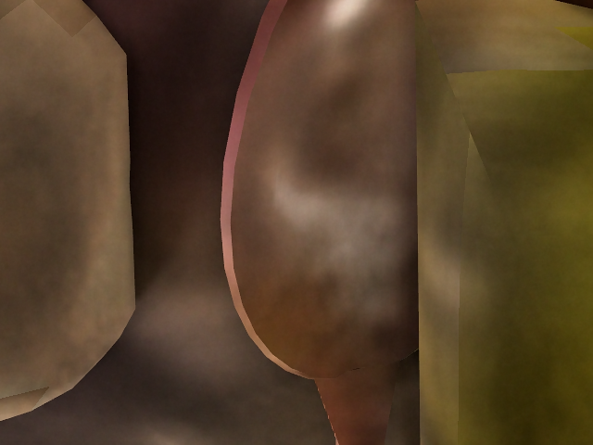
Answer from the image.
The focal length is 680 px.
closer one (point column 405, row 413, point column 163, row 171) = point column 163, row 171
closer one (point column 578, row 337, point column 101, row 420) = point column 578, row 337
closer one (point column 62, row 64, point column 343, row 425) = point column 62, row 64
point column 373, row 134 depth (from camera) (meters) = 0.068
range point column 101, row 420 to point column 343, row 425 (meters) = 0.037
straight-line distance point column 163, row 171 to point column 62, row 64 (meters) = 0.019
